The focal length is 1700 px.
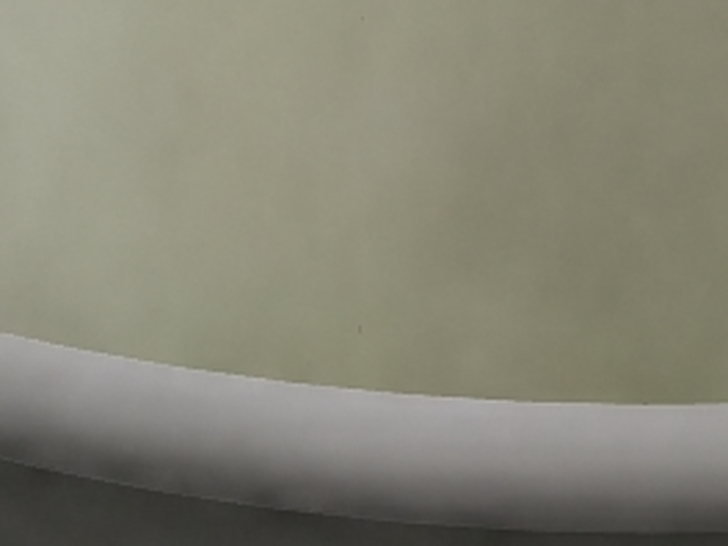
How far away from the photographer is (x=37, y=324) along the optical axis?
0.12m

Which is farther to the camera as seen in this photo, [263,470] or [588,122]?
[588,122]

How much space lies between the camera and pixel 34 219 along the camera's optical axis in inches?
4.73

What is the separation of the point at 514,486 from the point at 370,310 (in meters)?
0.10

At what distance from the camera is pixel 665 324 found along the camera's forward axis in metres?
0.13

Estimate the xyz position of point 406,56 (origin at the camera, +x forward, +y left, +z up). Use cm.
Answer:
(12.4, -0.3, 1.6)

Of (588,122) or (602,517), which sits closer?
(602,517)

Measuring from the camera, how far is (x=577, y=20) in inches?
4.72

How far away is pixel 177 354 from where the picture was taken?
13.6cm

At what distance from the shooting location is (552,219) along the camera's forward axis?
131 millimetres

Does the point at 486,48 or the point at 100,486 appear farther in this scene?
the point at 486,48

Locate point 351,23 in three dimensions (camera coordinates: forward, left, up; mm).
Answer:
(122, 1, 18)

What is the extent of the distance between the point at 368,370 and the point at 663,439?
0.344 feet

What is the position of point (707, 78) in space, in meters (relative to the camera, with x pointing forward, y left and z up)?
(0.117, -0.024, 0.013)

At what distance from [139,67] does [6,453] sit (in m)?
0.08

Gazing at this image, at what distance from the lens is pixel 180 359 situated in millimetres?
136

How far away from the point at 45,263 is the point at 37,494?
79 mm

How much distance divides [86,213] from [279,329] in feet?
0.07

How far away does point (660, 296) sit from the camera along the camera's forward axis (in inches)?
5.10

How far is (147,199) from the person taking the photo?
0.13 meters

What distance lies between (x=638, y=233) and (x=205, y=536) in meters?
0.09
